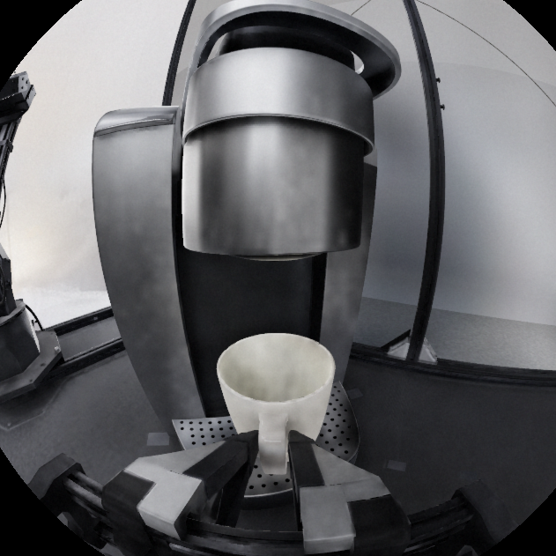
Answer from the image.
Estimate the camera's range to the coffee machine seen at [276, 191]. (in m) Just the number.
=> 0.079
What depth does the camera see the white cup seen at [278, 403] at? (in m) Just the number.
=> 0.114
What's the z-distance of point [329, 128] from the camera? (in m) Just the number.
=> 0.077
